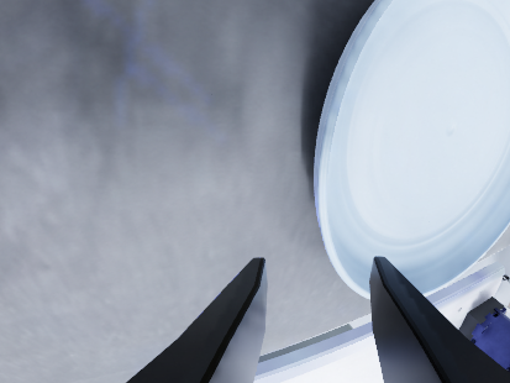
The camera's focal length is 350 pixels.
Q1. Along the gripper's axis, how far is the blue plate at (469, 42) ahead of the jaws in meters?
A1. 0.103

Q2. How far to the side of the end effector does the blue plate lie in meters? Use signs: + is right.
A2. 0.083

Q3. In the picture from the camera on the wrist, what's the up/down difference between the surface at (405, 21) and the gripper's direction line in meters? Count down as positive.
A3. -0.065

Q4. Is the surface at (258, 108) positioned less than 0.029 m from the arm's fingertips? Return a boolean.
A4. False

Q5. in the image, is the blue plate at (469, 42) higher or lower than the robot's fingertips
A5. Higher

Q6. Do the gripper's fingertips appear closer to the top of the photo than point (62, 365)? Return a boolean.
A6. True

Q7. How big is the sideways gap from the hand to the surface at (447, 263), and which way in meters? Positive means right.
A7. 0.093

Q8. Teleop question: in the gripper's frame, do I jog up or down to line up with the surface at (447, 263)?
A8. down

